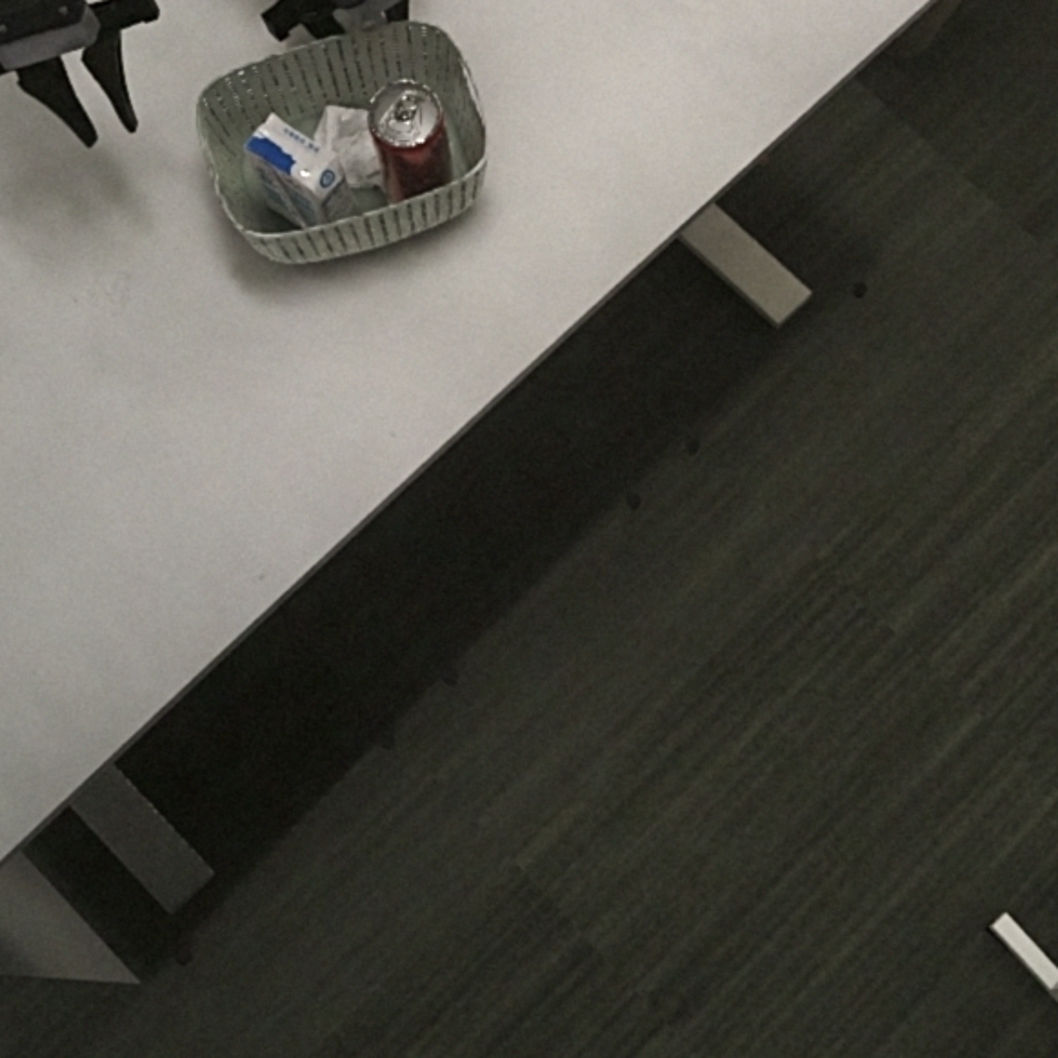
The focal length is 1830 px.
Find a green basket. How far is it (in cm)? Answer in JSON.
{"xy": [277, 229], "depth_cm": 148.0}
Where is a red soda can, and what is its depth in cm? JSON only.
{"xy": [426, 159], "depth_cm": 137.4}
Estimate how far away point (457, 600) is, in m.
2.148
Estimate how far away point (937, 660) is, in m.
2.155
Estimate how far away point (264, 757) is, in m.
2.080
